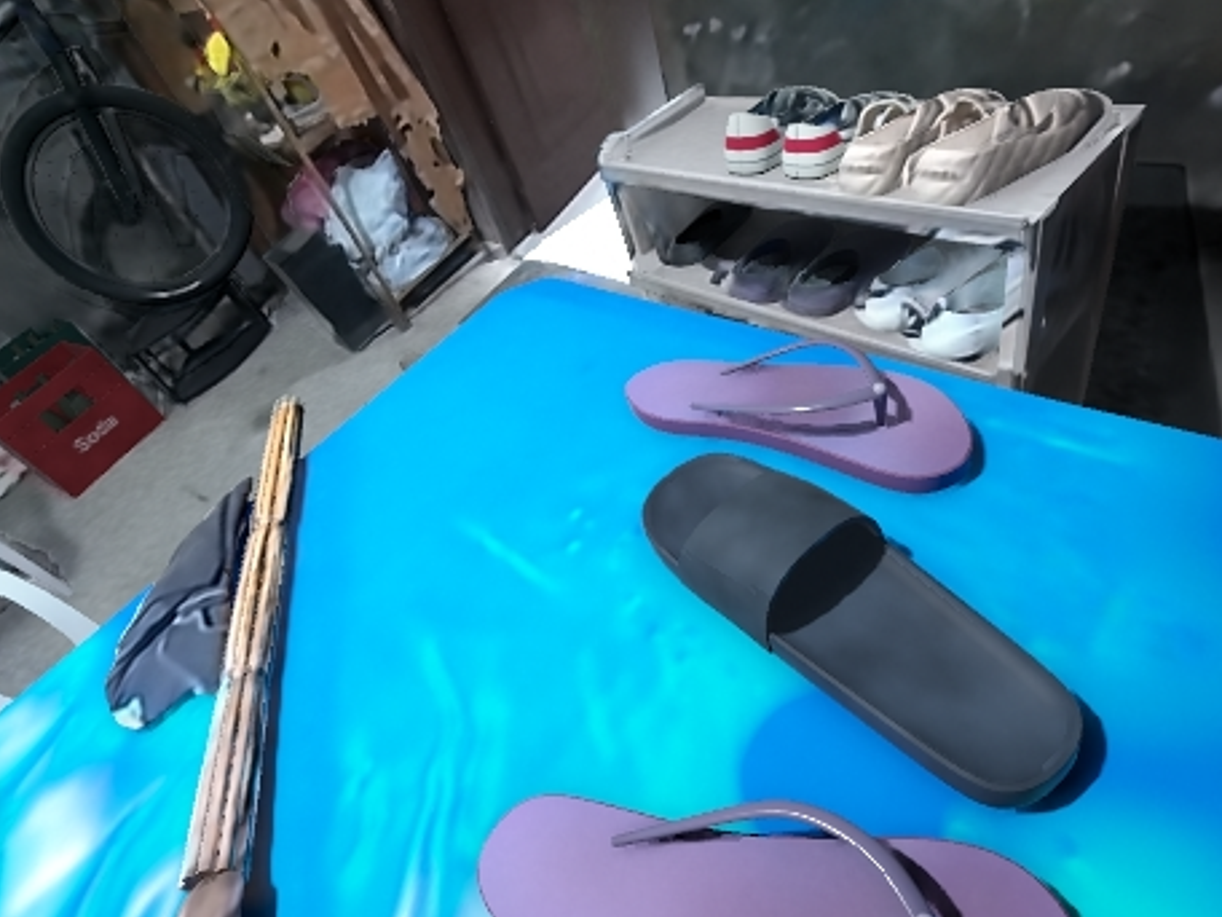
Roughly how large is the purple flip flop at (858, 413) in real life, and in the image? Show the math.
Actual span ≈ 23.6 cm
Edge pixels: (662, 363), (972, 442)
Span in the image = √((972 - 662)² + (442 - 363)²) = 320 px
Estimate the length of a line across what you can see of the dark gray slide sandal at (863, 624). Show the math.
Actual span ≈ 8.9 cm
Edge pixels: (817, 687), (911, 560)
Span in the image = √((911 - 817)² + (687 - 560)²) = 158 px
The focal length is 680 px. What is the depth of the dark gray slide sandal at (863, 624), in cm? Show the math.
Distance from the camera = focal length · actual span / span in the image = 680 · 8.9 / 158 = 38.3 cm
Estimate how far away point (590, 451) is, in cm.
56.4
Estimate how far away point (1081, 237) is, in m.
0.757
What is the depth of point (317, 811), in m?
0.420
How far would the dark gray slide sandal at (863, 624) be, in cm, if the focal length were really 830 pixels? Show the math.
Distance from the camera = focal length · actual span / span in the image = 830 · 8.9 / 158 = 46.8 cm
